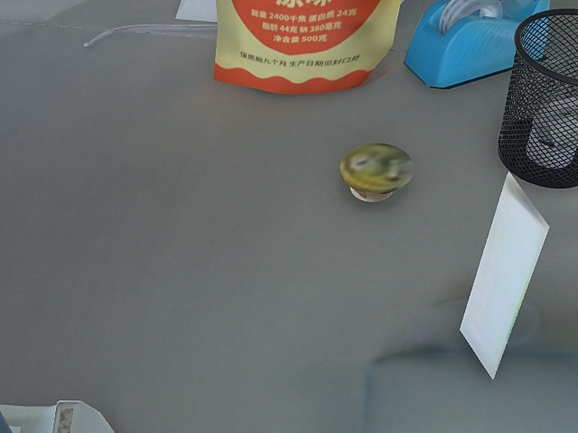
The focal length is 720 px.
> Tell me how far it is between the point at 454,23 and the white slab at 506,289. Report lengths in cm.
29.5 cm
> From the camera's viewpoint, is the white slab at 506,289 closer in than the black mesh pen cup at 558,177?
Yes.
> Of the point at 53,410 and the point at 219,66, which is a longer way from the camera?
The point at 219,66 is deeper.
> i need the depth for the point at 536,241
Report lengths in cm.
The point at 536,241 sits about 30.0 cm away.
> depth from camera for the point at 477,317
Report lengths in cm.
The point at 477,317 sits about 39.7 cm away.
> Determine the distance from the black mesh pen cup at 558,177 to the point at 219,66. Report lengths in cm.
That's roughly 28.2 cm.
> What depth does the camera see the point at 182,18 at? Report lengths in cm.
About 67.6 cm from the camera.
